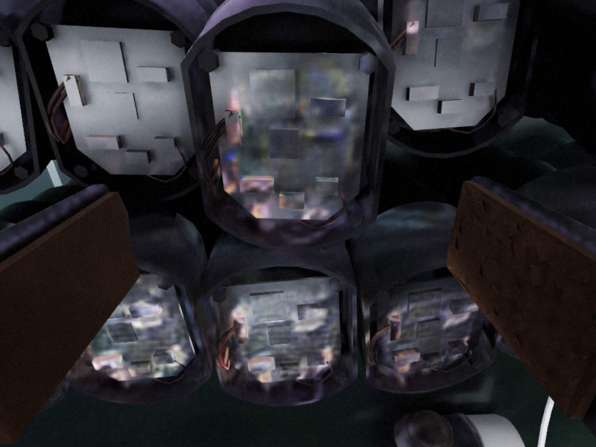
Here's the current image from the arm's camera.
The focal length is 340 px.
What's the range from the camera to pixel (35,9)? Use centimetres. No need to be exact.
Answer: Roughly 12 cm.
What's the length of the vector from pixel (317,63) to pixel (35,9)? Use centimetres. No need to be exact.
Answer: I get 10 cm.
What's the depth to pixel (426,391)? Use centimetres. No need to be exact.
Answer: The camera is 17 cm from pixel (426,391).
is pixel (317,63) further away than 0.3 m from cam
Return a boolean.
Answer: false
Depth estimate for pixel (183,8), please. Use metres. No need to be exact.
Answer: Pixel (183,8) sits about 0.13 m away.
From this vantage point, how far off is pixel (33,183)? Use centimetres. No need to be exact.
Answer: Close to 25 cm.
